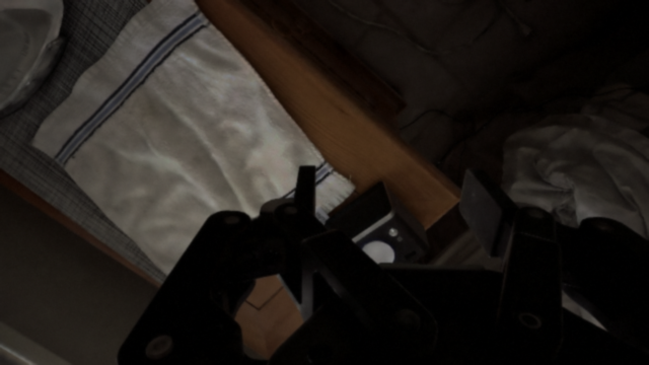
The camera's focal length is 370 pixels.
Operator: Camera distance of the surface at (146,323)? Don't use digits.
Robot: Seventy-eight millimetres.
Operator: Is the surface at (600,277) farther from the camera than the surface at (136,102)? True or false?
Robot: False.
Operator: Depth estimate for the surface at (211,314), please. Don't use digits.
Robot: Eighty millimetres.
